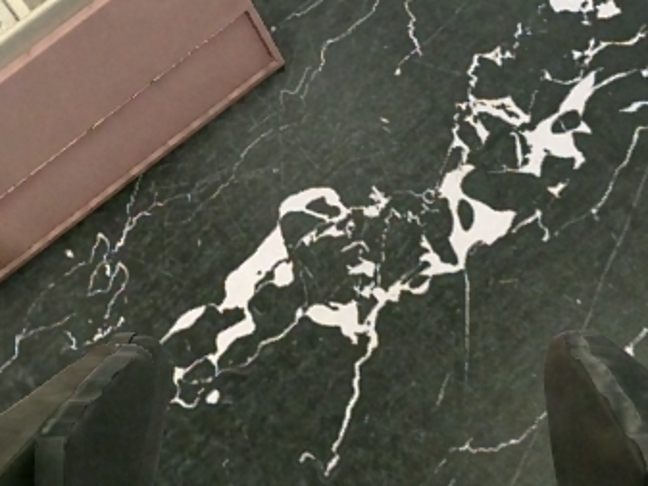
> If I'm looking through this camera, how far away is point x=495, y=168?
A. 348 millimeters B. 819 millimeters C. 534 millimeters
A. 348 millimeters
> How distant is point x=370, y=18 from point x=83, y=229?
A. 118 millimeters B. 83 millimeters C. 169 millimeters
A. 118 millimeters
> From the camera's point of view, is point x=452, y=181 more than 600 millimeters away?
A. Yes B. No
B. No
> What's the depth of point x=83, y=229 in this frame?
A. 562 millimeters B. 1259 millimeters C. 841 millimeters D. 376 millimeters
D. 376 millimeters
> In this photo, does point x=25, y=477 lie less than 70 millimeters from the point the shot was taken from?
A. Yes B. No
B. No
> Can you measure point x=495, y=168 to point x=531, y=25?
A. 51 millimeters B. 32 millimeters C. 20 millimeters D. 12 millimeters
A. 51 millimeters
> Is point x=514, y=164 less than 100 millimeters away from where the picture was taken?
A. No B. Yes
A. No
